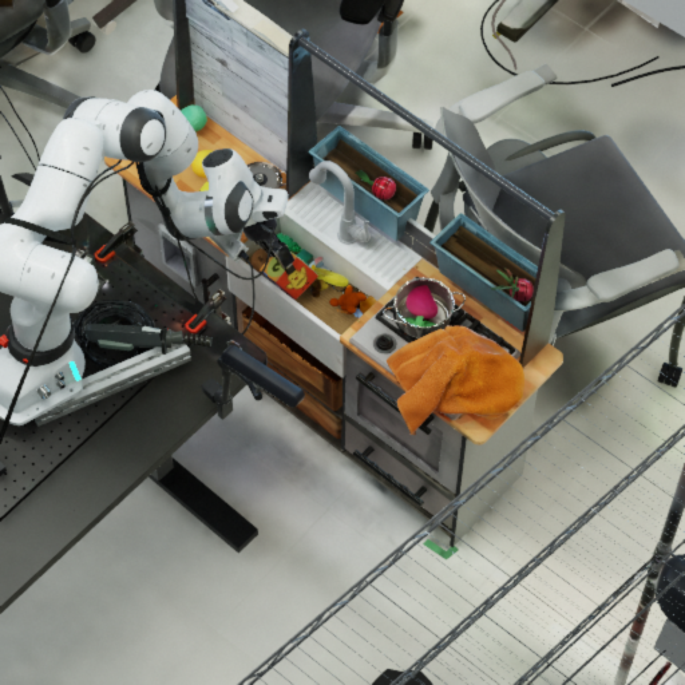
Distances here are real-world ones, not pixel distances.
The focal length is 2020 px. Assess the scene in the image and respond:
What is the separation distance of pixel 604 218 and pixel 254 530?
1.087m

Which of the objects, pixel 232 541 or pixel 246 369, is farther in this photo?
pixel 232 541

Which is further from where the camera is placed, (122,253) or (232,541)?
(232,541)

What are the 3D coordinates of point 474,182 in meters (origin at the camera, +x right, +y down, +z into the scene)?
(0.295, -0.358, 4.526)

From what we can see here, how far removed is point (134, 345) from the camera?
4098 millimetres

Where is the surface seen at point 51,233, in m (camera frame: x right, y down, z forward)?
(-0.542, -0.203, 3.765)

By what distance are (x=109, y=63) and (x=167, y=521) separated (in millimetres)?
1407

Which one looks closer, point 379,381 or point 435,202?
point 379,381

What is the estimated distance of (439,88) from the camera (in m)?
5.453

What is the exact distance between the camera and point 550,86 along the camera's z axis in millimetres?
5461

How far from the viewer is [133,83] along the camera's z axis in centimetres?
545.4

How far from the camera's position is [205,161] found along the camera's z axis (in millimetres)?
4210

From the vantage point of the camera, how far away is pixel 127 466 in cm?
403.2

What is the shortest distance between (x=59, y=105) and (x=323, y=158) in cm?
112.1

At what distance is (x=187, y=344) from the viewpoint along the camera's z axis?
4.172 m

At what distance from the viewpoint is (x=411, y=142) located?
5356 millimetres

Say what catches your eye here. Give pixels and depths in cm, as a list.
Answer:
- red toy (385, 189): 436.5 cm
- orange towel (470, 371): 417.1 cm
- large silver pot (443, 295): 433.7 cm

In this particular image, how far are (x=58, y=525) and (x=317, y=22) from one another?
5.234ft
